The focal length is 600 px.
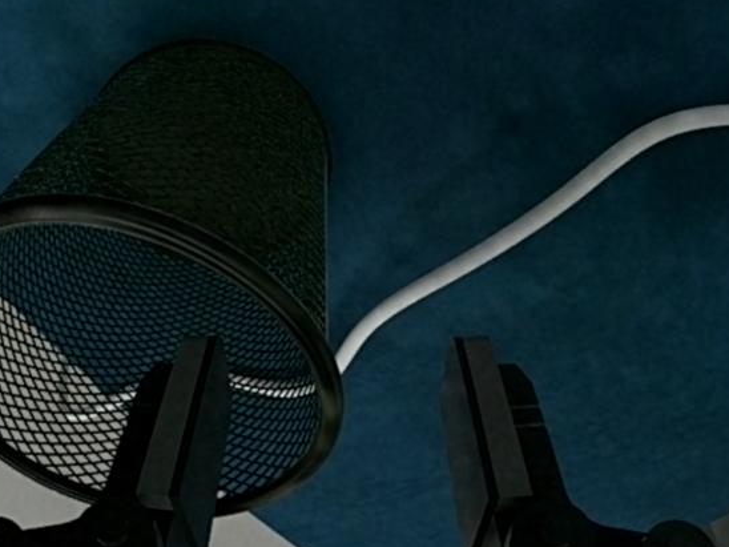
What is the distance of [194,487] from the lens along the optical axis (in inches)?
3.45

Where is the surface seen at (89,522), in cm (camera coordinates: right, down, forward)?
(-3.8, 3.5, 7.3)

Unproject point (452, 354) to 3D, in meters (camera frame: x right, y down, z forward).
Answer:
(0.016, 0.015, 0.108)

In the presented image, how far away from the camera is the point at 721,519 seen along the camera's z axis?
1.586 ft

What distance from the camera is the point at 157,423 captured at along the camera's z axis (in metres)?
0.089

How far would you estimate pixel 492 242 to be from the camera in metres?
0.168

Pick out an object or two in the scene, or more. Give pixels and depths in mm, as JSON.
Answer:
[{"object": "black mesh pen holder", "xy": [158, 144], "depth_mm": 103}]

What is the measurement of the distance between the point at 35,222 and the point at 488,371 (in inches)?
3.01

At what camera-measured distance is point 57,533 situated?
2.97 inches

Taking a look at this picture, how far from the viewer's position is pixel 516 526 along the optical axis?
75 millimetres

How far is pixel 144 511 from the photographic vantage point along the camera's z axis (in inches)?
2.96

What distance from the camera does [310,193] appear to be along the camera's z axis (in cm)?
13.3
